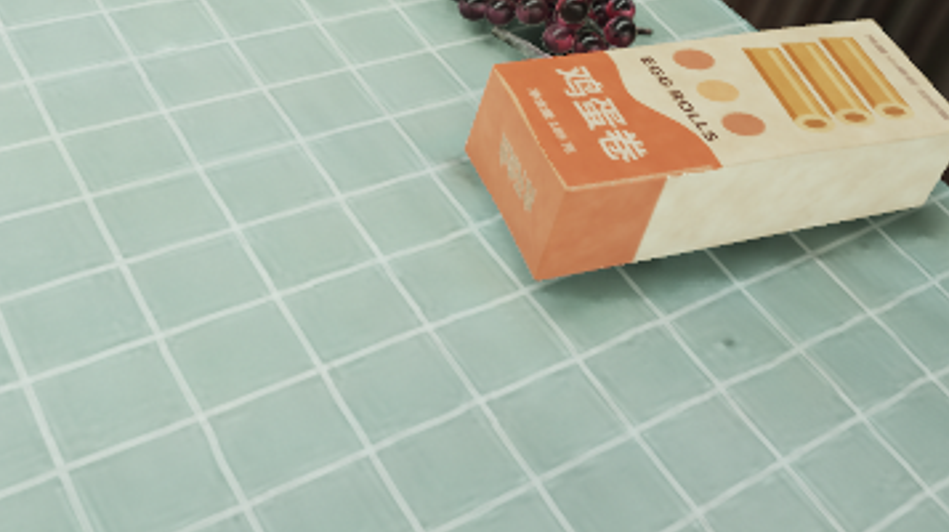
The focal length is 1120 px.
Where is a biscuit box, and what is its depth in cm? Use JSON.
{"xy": [647, 166], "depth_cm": 45.5}
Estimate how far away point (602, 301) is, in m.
0.47
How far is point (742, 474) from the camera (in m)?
0.42
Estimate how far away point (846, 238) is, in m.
0.54
